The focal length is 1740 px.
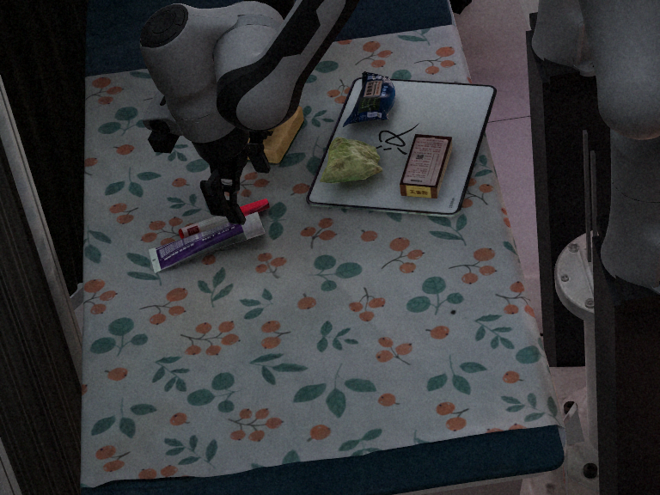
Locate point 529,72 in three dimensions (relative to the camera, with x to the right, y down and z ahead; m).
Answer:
(0.324, -0.284, 2.828)

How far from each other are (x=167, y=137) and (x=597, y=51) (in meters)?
0.579

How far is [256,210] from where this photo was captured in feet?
8.318

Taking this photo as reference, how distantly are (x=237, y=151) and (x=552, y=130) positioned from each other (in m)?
0.669

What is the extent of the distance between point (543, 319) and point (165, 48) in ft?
4.231

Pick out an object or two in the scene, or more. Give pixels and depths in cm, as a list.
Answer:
- blue snack packet [377,86]: 267.5 cm

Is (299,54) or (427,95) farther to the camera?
(427,95)

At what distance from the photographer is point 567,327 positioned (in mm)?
3058

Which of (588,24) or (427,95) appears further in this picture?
(427,95)

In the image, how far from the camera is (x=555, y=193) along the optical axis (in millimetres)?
2847

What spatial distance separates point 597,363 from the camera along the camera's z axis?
257.7 cm

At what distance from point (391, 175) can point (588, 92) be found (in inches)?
14.62

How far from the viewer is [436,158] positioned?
8.353ft

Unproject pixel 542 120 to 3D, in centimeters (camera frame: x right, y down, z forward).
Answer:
(33.7, -20.1, 276.2)

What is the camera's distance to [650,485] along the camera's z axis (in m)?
2.581

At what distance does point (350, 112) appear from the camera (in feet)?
8.816

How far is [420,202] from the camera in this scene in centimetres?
251.3

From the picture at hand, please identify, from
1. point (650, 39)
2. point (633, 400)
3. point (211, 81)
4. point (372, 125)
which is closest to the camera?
point (650, 39)
